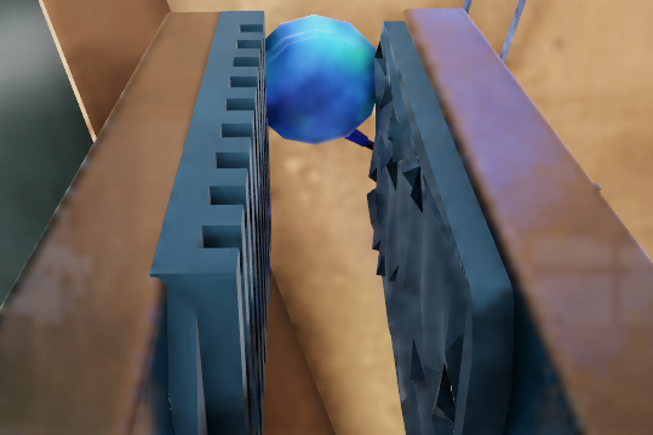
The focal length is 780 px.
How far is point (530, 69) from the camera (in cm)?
10.4
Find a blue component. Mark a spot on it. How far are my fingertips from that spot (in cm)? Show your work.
Where the fingertips would meet: at (316, 127), depth ~ 7.7 cm
Blue component: at (326, 95), depth ~ 7.3 cm
Forward = object depth - fingertip depth = 7.3 - 7.7 = -0.4 cm
Right of the fingertips ~ 0.1 cm
Down from the fingertips ~ -0.3 cm
Total distance = sqrt(forward**2 + right**2 + down**2) = sqrt((-0.4)**2 + 0.1**2 + (-0.3)**2) = 0.5 cm
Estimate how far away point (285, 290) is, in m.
0.122
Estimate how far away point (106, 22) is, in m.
0.099
